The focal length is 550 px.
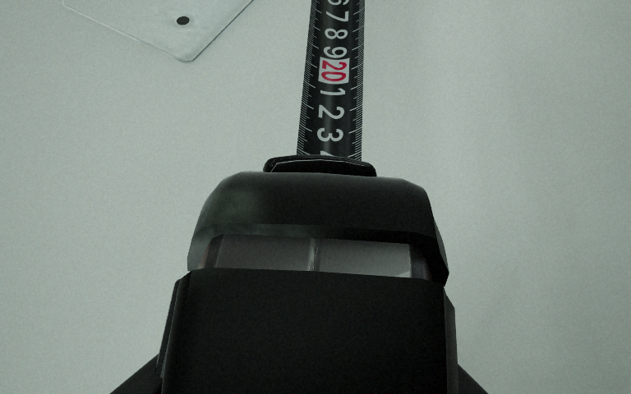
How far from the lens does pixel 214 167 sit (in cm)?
31.0

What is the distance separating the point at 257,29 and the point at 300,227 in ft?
1.023

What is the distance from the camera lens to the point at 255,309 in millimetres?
74

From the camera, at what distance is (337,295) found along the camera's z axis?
2.94 inches

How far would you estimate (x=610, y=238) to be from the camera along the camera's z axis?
291 mm

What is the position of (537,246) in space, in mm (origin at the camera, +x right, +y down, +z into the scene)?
(117, 26, 288)

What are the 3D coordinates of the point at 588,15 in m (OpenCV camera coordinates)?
(0.191, -0.127, 0.383)

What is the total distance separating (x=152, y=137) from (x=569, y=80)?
26.3cm

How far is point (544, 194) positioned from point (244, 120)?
0.583 ft

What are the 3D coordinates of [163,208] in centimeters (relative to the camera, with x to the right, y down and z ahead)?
(-8.3, 0.6, 29.6)

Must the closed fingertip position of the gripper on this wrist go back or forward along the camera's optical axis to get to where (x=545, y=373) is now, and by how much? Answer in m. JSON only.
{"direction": "forward", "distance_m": 0.139}

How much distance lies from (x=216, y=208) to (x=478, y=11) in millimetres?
349

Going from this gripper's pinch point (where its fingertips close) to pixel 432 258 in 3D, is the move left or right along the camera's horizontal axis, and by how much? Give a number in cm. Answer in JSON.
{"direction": "right", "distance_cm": 2.0}

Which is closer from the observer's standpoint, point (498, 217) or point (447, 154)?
point (498, 217)

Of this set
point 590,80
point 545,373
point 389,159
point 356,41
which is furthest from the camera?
point 590,80

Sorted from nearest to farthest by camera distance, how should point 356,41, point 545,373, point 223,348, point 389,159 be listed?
point 223,348
point 356,41
point 545,373
point 389,159

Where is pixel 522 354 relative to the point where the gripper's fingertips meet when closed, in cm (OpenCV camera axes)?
(10.0, 4.1, 14.4)

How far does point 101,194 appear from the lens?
0.985 ft

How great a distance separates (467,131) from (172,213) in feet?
0.584

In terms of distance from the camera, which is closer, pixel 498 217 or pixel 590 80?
pixel 498 217

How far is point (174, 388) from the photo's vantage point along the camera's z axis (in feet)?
0.233

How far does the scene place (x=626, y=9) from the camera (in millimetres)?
387

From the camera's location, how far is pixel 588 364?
256 mm

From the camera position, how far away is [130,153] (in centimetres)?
31.5

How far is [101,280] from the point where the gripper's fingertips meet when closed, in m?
0.191

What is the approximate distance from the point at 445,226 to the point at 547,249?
5.4 centimetres

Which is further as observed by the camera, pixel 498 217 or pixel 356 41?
pixel 498 217
